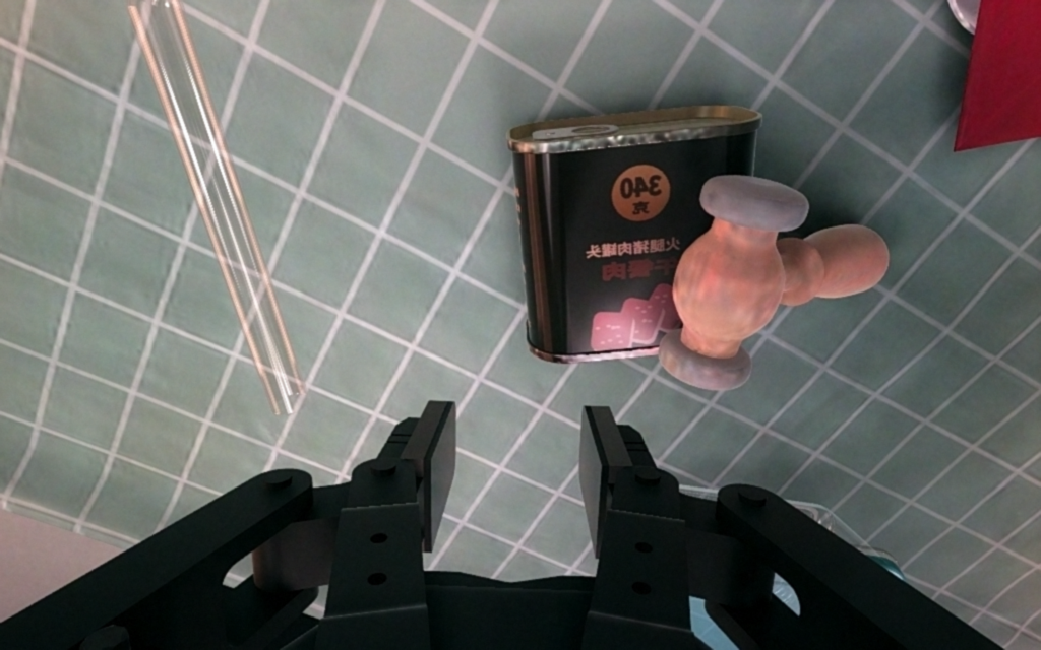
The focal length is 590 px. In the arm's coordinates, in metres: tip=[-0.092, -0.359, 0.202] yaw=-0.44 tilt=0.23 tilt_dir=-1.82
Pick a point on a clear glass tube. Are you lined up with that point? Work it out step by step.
Clear glass tube: at (218, 182)
Spot straight below the gripper: (511, 256)
Gap right in the image ≈ -0.123 m
Gap up in the image ≈ 0.037 m
Image right, in the arm's axes = (cos(yaw), sin(yaw)) = (cos(-0.44), sin(-0.44)) = (0.905, -0.426)
Image up, in the arm's axes = (-sin(yaw), cos(yaw)) = (0.426, 0.905)
Move = gap right · image right + gap up · image up = -0.123 · (0.905, -0.426) + 0.037 · (0.426, 0.905) = (-0.096, 0.086) m
Target = tip + move = (-0.092, -0.359) + (-0.096, 0.086) = (-0.188, -0.273) m
Distance to move = √((-0.096)² + 0.086²) = 0.129 m
Lined up (within 0.02 m)? 0.129 ≥ 0.02, so no
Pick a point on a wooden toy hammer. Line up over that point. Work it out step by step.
Wooden toy hammer: at (734, 304)
Spot straight below the gripper: (511, 256)
Gap right in the image ≈ 0.074 m
Gap up in the image ≈ 0.016 m (measured parallel to the ground, though from here the point appears below the landing spot)
Image right, in the arm's axes = (cos(yaw), sin(yaw)) = (cos(-0.44), sin(-0.44)) = (0.905, -0.426)
Image up, in the arm's axes = (-sin(yaw), cos(yaw)) = (0.426, 0.905)
Move = gap right · image right + gap up · image up = 0.074 · (0.905, -0.426) + 0.016 · (0.426, 0.905) = (0.074, -0.017) m
Target = tip + move = (-0.092, -0.359) + (0.074, -0.017) = (-0.018, -0.376) m
Distance to move = √(0.074² + (-0.017)²) = 0.076 m
Lined up already (within 0.02 m)? 0.076 ≥ 0.02, so no
